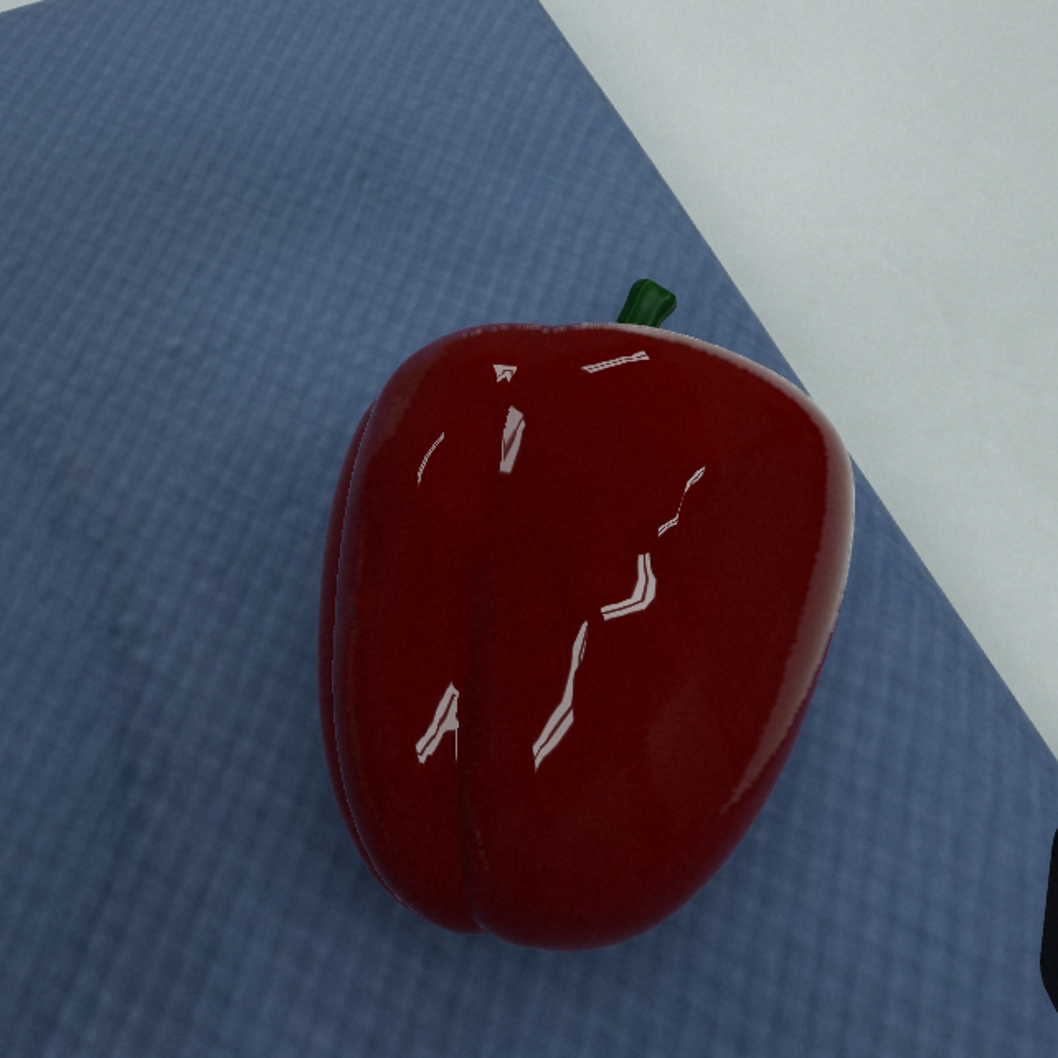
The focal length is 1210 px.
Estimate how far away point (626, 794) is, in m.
0.152
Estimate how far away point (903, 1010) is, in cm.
18.6
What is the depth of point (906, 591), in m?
0.229
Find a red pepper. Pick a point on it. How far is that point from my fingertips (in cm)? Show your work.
Where the fingertips would meet: pixel (491, 894), depth: about 8.0 cm
Red pepper: pixel (499, 654), depth: about 15.4 cm
Forward = object depth - fingertip depth = 15.4 - 8.0 = 7.4 cm
Right of the fingertips: about -0.5 cm
Down from the fingertips: about -0.2 cm
Straight-line distance = sqrt(forward^2 + right^2 + down^2) = sqrt(7.4^2 + (-0.5)^2 + (-0.2)^2) = 7.4 cm
